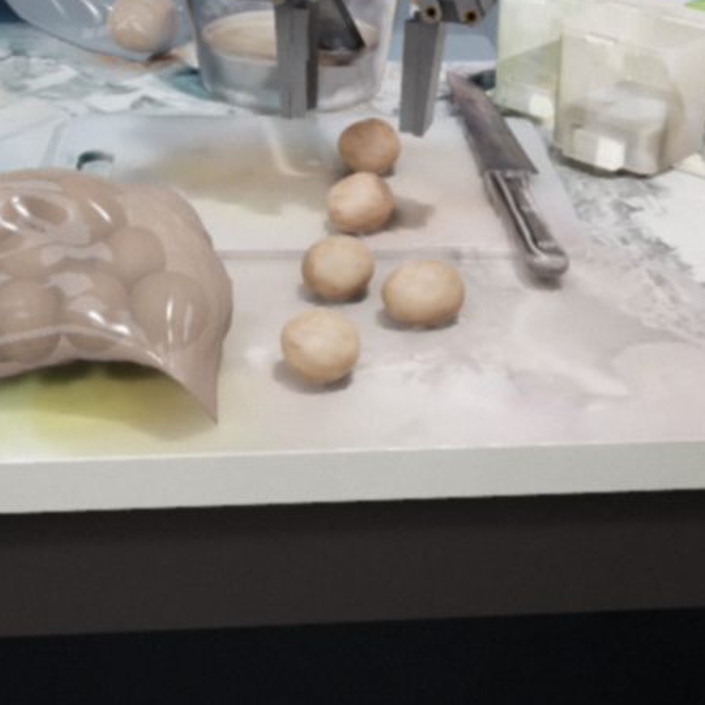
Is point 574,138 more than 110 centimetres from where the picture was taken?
no
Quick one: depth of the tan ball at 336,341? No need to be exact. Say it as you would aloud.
sixty-three centimetres
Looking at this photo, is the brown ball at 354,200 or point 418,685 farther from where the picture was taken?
point 418,685
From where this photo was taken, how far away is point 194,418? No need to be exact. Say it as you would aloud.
sixty-two centimetres
